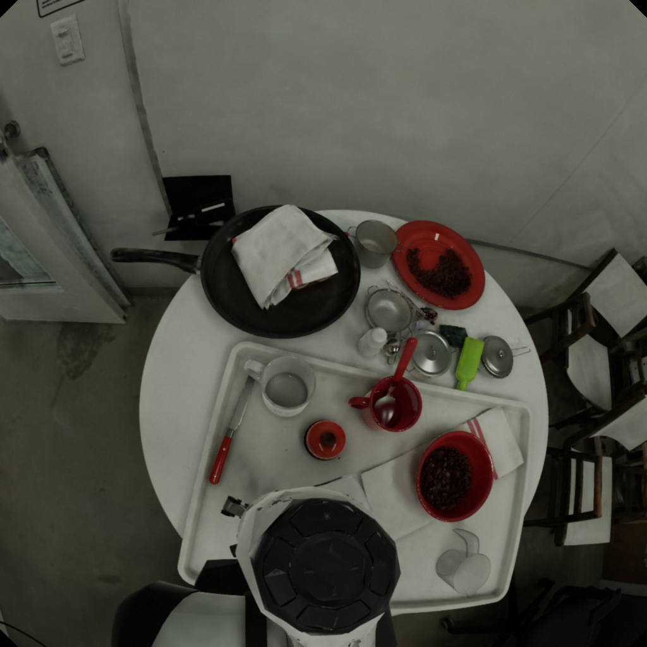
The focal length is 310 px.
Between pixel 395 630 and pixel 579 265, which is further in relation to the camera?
pixel 579 265

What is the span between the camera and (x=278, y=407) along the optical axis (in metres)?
0.419

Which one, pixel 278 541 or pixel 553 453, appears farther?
pixel 553 453

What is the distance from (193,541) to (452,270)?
78.8 centimetres

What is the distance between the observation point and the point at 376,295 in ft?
2.007

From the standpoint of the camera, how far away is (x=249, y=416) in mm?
499

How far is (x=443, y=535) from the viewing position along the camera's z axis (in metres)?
0.451

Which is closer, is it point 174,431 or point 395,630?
point 174,431

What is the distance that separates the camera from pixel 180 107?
20.33 inches

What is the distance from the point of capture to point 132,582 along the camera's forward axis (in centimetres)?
77.7

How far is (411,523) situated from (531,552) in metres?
1.416

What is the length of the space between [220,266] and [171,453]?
37.8 cm

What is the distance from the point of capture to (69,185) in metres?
0.638

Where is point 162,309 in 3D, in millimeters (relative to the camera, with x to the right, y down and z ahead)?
(-756, -64, 1300)

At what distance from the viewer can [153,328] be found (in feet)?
4.124

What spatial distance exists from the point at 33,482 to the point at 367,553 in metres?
1.683

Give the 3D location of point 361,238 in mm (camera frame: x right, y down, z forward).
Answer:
(89, -198, 691)
